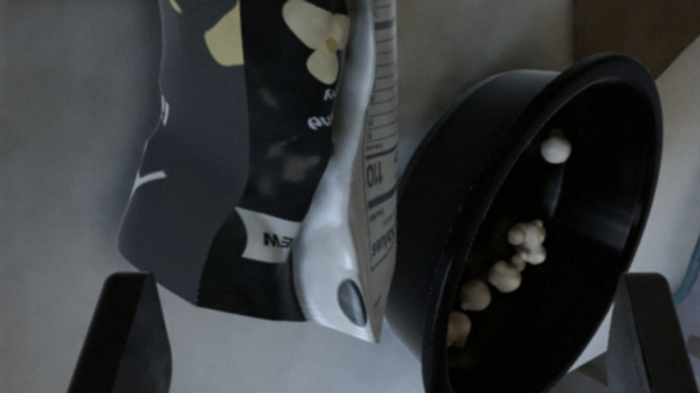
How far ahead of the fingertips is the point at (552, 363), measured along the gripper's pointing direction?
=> About 22.6 centimetres.
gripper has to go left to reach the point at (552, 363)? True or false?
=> false
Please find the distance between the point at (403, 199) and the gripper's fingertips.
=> The fingertips are 24.8 centimetres from the point at (403, 199).
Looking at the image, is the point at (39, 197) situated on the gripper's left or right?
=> Left!
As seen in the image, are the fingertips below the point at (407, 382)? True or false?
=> False.
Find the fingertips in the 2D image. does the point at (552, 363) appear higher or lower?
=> In the 2D image, the point at (552, 363) appears lower than the fingertips.
